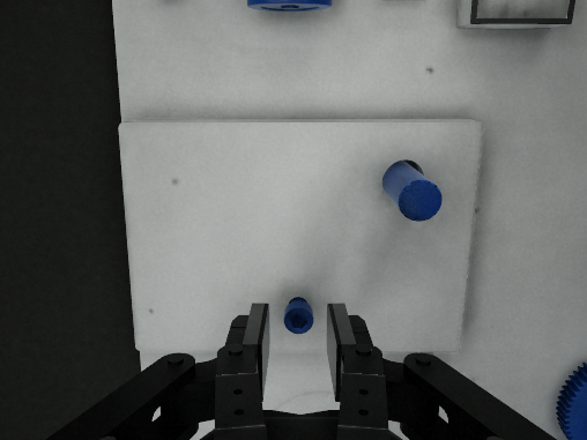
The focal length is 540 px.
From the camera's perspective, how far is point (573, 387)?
264 mm

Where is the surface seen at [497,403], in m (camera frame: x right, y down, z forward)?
(0.056, 0.050, 0.146)

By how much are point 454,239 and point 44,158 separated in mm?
190

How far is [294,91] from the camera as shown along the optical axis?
23.3 centimetres

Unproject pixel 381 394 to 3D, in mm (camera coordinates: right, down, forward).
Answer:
(23, 46, 142)

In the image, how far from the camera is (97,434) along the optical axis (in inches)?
5.27

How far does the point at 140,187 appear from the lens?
0.23 metres

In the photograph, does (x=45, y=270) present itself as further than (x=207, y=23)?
Yes

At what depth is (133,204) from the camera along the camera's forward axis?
23.3cm

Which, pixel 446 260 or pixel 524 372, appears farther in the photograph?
pixel 524 372

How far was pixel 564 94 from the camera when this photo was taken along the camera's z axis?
23.3 centimetres

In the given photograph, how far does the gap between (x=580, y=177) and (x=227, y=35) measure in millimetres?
169

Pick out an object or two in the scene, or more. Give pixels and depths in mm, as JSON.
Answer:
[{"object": "blue short rod", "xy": [411, 201], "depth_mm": 195}, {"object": "small blue cylinder", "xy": [297, 322], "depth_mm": 237}]

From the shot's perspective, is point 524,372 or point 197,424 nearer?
point 197,424

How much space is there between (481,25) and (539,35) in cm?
3.1

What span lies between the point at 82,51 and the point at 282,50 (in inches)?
3.46

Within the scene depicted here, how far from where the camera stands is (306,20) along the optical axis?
0.23 metres

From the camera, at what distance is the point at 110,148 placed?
24.7 cm
